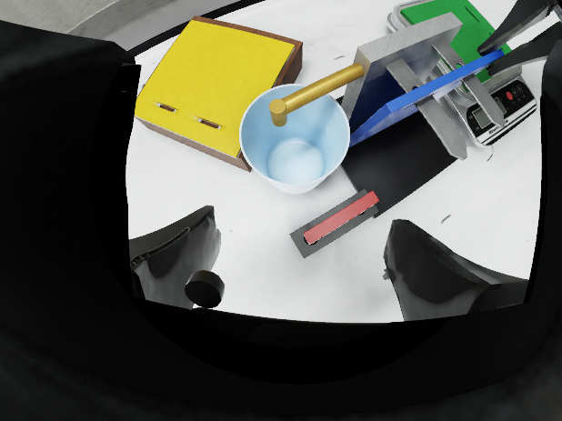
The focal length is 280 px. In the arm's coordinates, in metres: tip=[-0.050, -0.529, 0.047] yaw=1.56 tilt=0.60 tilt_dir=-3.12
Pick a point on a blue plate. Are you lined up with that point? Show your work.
Blue plate: pixel (443, 85)
Where the gripper would land if lowered vertically: (301, 240)
Gap right in the picture ≈ 0.077 m
Gap up in the picture ≈ 0.092 m
Picture right, in the arm's axes = (cos(yaw), sin(yaw)) = (cos(1.56), sin(1.56)) = (0.011, 1.000)
Picture up, in the arm's axes = (-sin(yaw), cos(yaw)) = (-1.000, 0.011)
Move = gap right × picture right + gap up × picture up = 0.077 × (0.011, 1.000) + 0.092 × (-1.000, 0.011) = (-0.091, 0.078) m
Target = tip + move = (-0.050, -0.529) + (-0.091, 0.078) = (-0.141, -0.451) m
Length of the move = √((-0.091)² + 0.078²) = 0.120 m
Lined up (within 0.02 m)? 0.120 ≥ 0.02, so no
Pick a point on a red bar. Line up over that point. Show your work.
Red bar: pixel (316, 232)
Where the gripper would land if lowered vertically: (301, 240)
Gap right in the picture ≈ 0.009 m
Gap up in the picture ≈ 0.006 m
Picture right, in the arm's axes = (cos(yaw), sin(yaw)) = (cos(1.56), sin(1.56)) = (0.011, 1.000)
Picture up, in the arm's axes = (-sin(yaw), cos(yaw)) = (-1.000, 0.011)
Move = gap right × picture right + gap up × picture up = 0.009 × (0.011, 1.000) + 0.006 × (-1.000, 0.011) = (-0.006, 0.009) m
Target = tip + move = (-0.050, -0.529) + (-0.006, 0.009) = (-0.056, -0.520) m
Length of the move = √((-0.006)² + 0.009²) = 0.011 m
Lined up before moving (within 0.02 m)? 0.011 < 0.02, so yes
